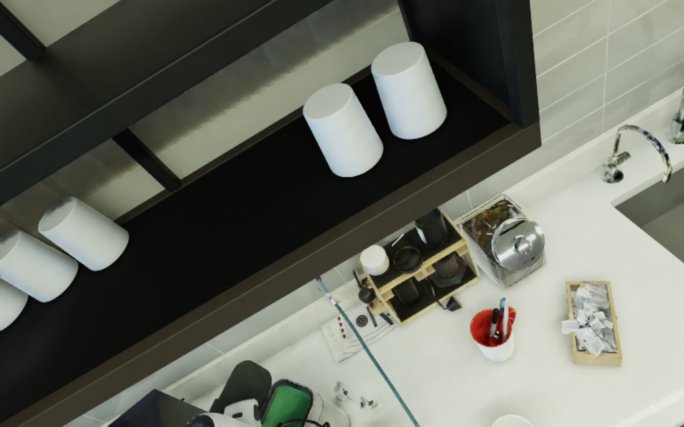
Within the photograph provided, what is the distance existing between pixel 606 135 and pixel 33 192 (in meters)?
1.326

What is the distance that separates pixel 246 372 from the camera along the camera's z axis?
37.02 inches

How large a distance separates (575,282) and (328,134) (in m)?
0.752

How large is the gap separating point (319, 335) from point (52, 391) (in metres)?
0.740

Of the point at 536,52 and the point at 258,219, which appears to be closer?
the point at 258,219

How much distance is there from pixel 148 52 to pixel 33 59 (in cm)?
30.0

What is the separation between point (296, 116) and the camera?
0.798 meters

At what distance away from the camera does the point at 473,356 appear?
3.481 feet

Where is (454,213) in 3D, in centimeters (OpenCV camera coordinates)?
(30.6, 0.1, 117.9)

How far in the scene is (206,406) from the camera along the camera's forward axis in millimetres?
1276

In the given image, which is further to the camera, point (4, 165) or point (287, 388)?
point (287, 388)

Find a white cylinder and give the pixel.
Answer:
[324,110]

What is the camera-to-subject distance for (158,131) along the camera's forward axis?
29.61 inches

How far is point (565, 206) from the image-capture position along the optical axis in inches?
47.37

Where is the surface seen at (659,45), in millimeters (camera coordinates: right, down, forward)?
(758, -401, 1034)

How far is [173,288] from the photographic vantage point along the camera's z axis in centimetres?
65.4

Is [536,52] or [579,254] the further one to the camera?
[579,254]

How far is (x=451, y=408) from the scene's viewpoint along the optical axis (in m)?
1.010
